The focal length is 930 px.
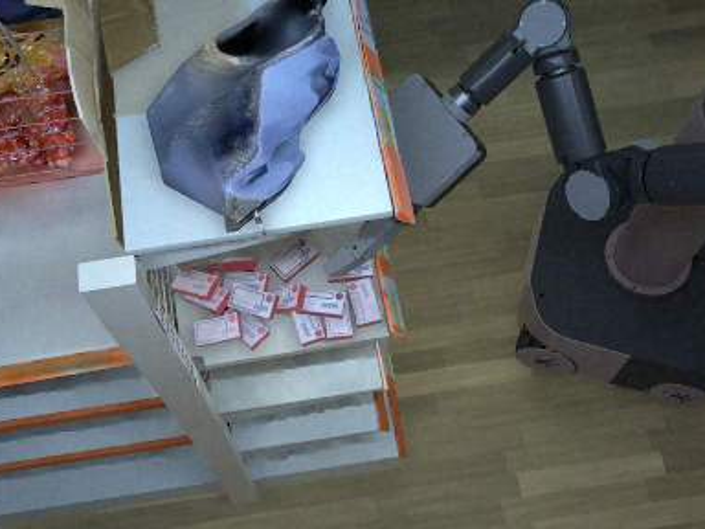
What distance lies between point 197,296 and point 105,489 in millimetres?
954

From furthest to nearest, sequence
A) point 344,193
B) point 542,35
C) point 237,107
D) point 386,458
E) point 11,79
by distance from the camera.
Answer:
point 386,458 > point 11,79 > point 542,35 > point 344,193 > point 237,107

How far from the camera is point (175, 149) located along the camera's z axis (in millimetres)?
934

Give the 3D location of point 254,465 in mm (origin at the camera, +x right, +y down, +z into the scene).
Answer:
(-223, 456, 2104)

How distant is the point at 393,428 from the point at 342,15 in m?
1.25

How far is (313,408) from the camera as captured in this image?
6.156 ft

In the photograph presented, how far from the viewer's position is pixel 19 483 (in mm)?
2087

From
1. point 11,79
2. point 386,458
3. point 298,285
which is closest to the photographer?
point 298,285

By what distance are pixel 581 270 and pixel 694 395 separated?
15.27 inches

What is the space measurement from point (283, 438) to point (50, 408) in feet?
1.54

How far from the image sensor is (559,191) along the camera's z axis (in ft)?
7.32

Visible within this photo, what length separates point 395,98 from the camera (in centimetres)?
123.3

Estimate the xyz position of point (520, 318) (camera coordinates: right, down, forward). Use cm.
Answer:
(40.4, 13.0, 226.2)

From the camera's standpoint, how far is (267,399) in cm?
158.5

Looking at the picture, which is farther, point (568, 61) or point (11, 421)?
point (11, 421)

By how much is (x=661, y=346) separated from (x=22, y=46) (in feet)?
4.74

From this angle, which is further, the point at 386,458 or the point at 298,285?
the point at 386,458

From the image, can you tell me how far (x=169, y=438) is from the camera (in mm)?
1854

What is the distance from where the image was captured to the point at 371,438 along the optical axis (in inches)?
83.86

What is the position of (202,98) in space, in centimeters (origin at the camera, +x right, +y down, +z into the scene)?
(-16.4, -18.2, 101.4)

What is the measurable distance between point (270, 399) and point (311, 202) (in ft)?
2.20

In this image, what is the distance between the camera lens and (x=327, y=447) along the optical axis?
2.12 meters

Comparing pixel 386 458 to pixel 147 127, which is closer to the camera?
pixel 147 127
